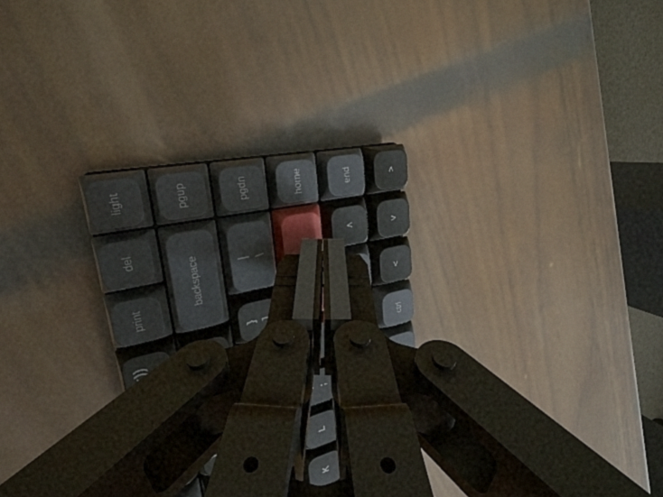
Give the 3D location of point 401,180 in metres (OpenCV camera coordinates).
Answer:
(0.027, -0.027, 0.157)

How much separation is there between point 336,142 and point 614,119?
1.670 metres

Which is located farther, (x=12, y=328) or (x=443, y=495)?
(x=443, y=495)

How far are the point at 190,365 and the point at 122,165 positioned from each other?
8.5 cm

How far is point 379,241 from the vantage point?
0.165 metres

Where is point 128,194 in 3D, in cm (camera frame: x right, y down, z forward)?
(-6.1, -1.7, 12.1)

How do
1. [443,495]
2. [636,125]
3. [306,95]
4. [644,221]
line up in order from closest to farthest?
[306,95], [443,495], [644,221], [636,125]

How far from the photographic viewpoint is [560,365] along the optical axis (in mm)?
245

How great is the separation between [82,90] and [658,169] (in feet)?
2.139

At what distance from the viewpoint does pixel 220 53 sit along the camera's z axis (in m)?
0.140

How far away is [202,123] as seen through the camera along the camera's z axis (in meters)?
0.144

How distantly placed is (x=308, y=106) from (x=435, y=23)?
69mm

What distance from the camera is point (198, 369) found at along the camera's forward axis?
8.8 cm

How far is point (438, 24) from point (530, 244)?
121 mm

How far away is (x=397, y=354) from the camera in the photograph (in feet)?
0.322

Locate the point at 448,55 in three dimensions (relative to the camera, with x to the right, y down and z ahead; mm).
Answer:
(51, -85, 174)

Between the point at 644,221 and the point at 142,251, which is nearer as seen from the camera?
the point at 142,251

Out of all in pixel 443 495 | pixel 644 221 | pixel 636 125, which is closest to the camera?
pixel 443 495

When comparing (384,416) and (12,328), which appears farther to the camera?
(12,328)

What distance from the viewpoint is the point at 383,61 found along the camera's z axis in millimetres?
163

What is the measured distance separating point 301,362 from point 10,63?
0.127 m

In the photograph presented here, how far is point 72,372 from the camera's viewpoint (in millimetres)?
147

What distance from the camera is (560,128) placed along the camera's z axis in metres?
0.206
